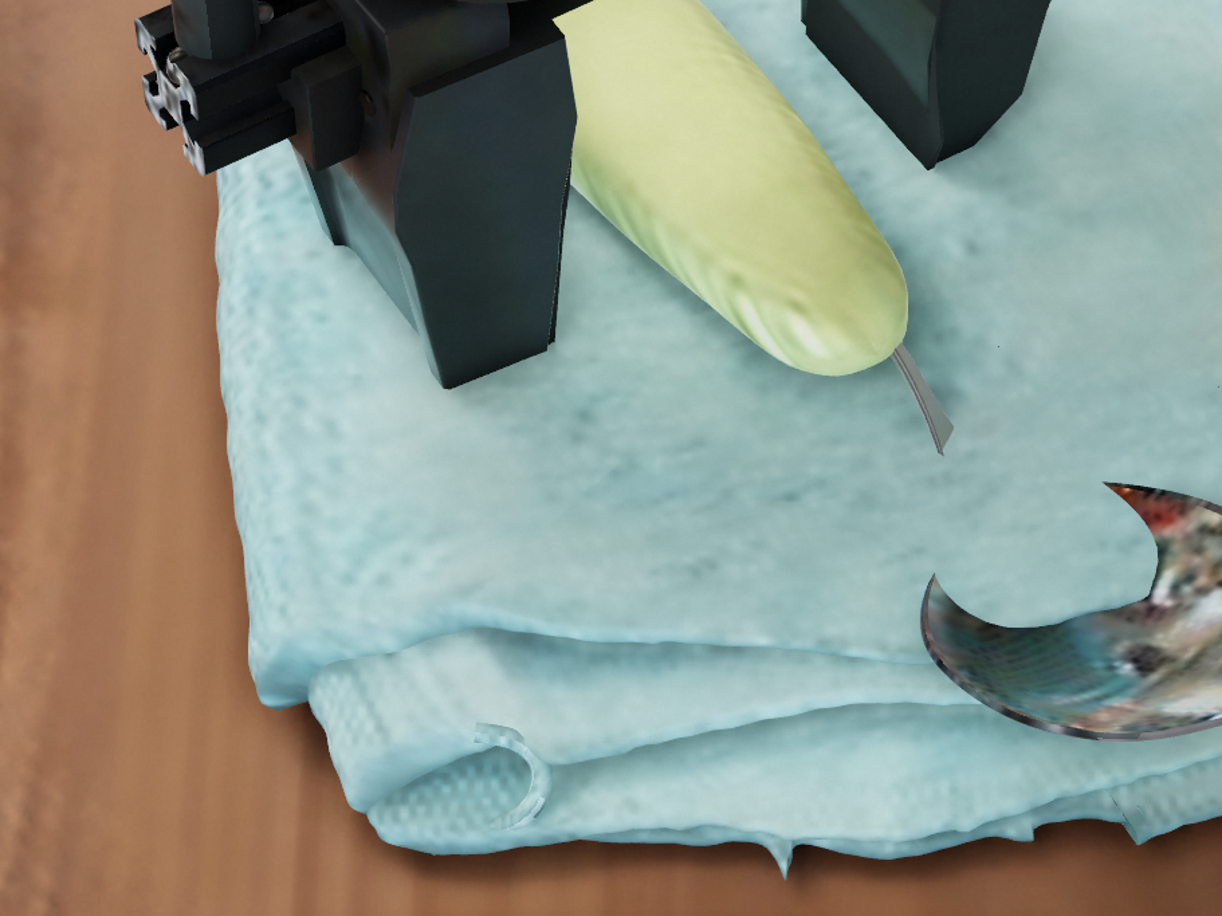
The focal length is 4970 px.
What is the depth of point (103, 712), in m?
0.429
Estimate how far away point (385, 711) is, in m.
0.418
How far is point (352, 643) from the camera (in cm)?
42.1
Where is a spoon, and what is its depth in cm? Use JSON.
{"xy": [651, 86], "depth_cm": 44.9}
